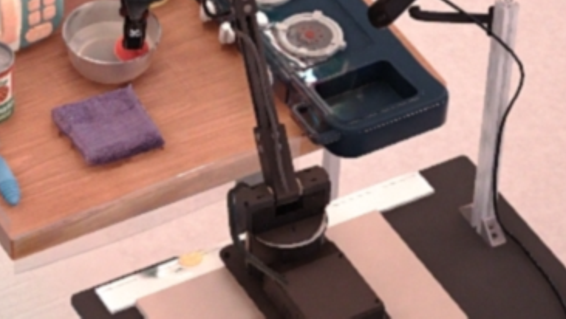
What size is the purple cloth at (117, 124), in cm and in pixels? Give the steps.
Physical size ≈ 9.9 cm
Opposite edges: (70, 139), (148, 115)
Size in pixels = √((148 − 70)² + (139 − 115)²) = 82 px
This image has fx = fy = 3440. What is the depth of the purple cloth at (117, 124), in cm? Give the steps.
Distance = focal length × physical size / size in pixels = 3440 × 9.9 / 82 = 415.3 cm
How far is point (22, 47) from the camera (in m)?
4.232
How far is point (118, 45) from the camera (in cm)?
419.6
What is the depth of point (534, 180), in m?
5.110
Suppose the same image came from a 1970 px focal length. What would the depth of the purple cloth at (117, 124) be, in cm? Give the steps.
Distance = focal length × physical size / size in pixels = 1970 × 9.9 / 82 = 237.8 cm
